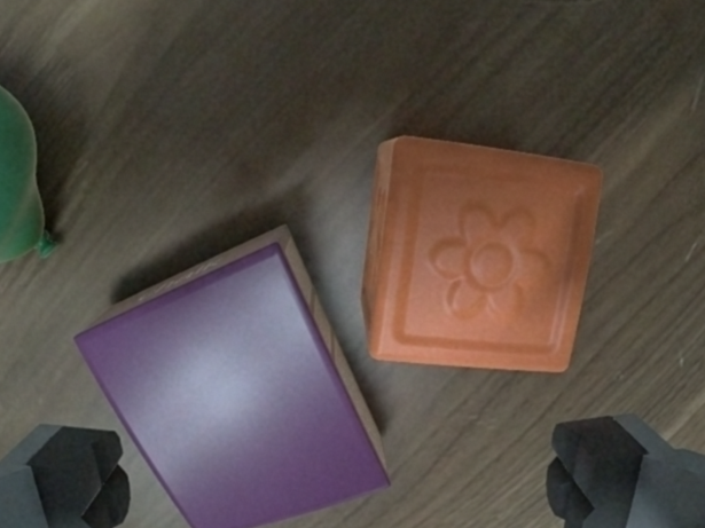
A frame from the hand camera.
<question>Can you tell if the spot at pixel x=491, y=344 is more than 27cm away from the camera? (Y/N)</question>
<answer>N</answer>
<question>How far off is the orange block at x=495, y=290 from whoever took this picture? Measure in centimeters. Just the number.</question>
<answer>13.2</answer>
<question>Compared with the spot at pixel x=196, y=489, is the spot at pixel x=613, y=527 farther from the camera? (Y/N)</question>
<answer>N</answer>
<question>How much distance separates the camera from the spot at pixel x=391, y=474? Measure in centimeters. Just the number.</question>
<answer>20.2</answer>
<question>Tell me which of the spot at pixel x=104, y=495 and the spot at pixel x=679, y=408 is more distant from the lens.</question>
<answer>spot at pixel x=679, y=408</answer>
<question>Quick check: how far is the spot at pixel x=613, y=527 from the orange block at x=495, y=290? Measure in centimeters. Just the number.</question>
<answer>6.8</answer>
<question>How far off is the spot at pixel x=679, y=408 from the spot at pixel x=196, y=489? Measure in centimeters. Just the number.</question>
<answer>19.2</answer>
